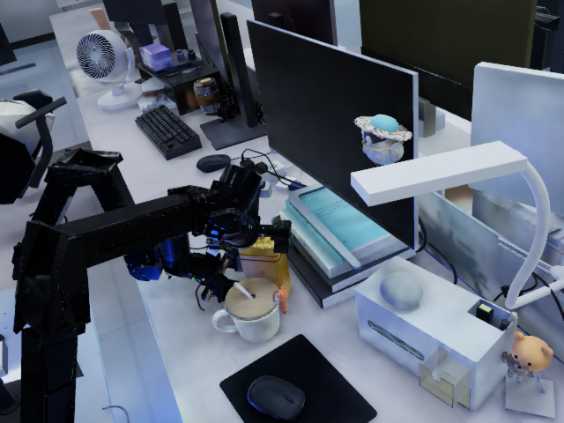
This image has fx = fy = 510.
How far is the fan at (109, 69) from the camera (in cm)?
202.9
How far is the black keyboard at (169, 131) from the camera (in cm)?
183.3
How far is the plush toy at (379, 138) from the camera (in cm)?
73.2
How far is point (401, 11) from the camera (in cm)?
117.7
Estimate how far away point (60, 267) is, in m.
0.55
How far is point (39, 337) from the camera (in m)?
0.59
